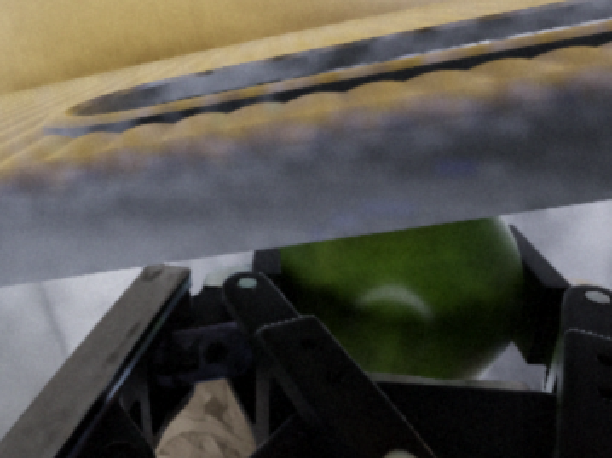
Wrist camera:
- For this image, is pixel x=297, y=302 less than 0.09 metres away from the camera?
Options: Yes | No
- No
- Estimate the real-world distance between pixel x=191, y=138 and pixel x=345, y=372.
Options: 0.070 metres | 0.036 metres | 0.137 metres | 0.268 metres
- 0.070 metres
- What distance separates pixel x=188, y=101 from pixel x=60, y=174?
Options: 0.063 metres | 0.115 metres | 0.035 metres | 0.019 metres
- 0.035 metres
- closer to camera: pixel x=60, y=174 or pixel x=384, y=360?
Options: pixel x=60, y=174 | pixel x=384, y=360
- pixel x=60, y=174
- How far is pixel x=188, y=101 from where the picture was taken?
Options: 0.091 metres | 0.058 metres
- 0.058 metres
- Depth reading at pixel x=345, y=372?
Options: 0.090 metres | 0.126 metres | 0.064 metres
- 0.090 metres
- From the camera, how far is pixel x=191, y=138?
Options: 0.046 metres | 0.027 metres
- 0.027 metres
